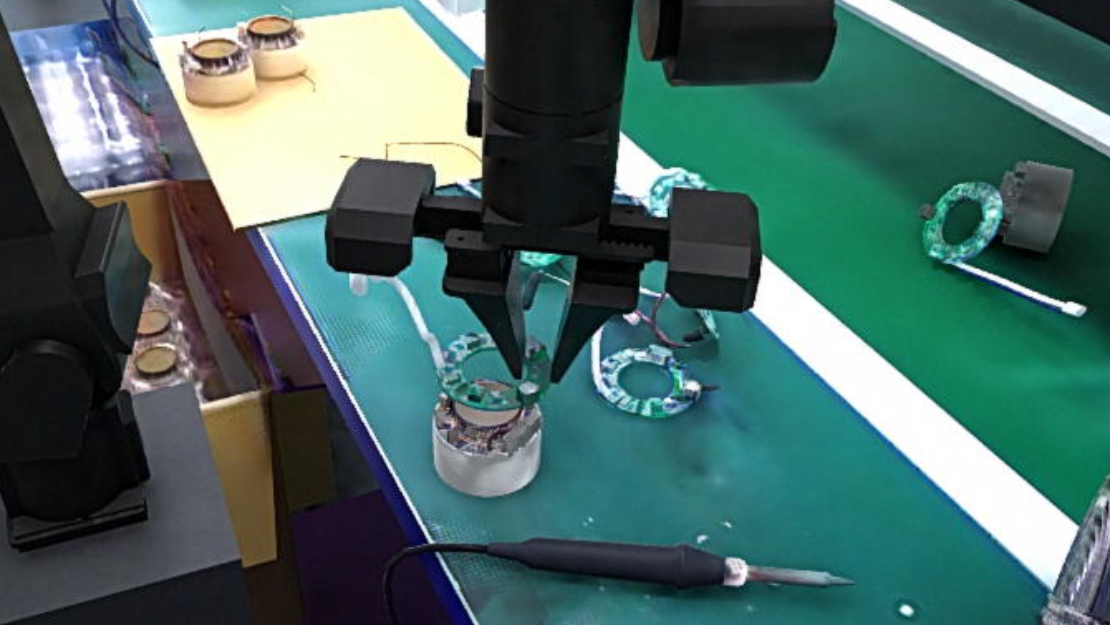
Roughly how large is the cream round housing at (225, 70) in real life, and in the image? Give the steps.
True span ≈ 5.6 cm
Endpoints: (182, 78), (253, 66)
Apparent span = √((253 − 182)² + (78 − 66)²) = 72 px
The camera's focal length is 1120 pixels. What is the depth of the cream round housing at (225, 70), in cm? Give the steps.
Depth = focal length × true span / apparent span = 1120 × 5.6 / 72 = 87.1 cm
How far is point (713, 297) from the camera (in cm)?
47.2
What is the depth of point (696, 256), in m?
0.466
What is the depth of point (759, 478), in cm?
58.3
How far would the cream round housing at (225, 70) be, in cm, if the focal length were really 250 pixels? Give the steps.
Depth = focal length × true span / apparent span = 250 × 5.6 / 72 = 19.4 cm
